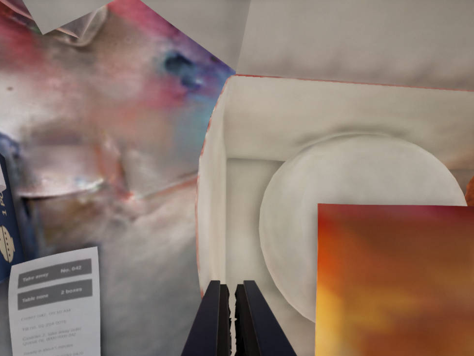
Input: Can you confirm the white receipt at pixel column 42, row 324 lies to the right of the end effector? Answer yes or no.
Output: no
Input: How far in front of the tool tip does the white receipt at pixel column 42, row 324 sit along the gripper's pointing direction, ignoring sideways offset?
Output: Something like 118 mm.
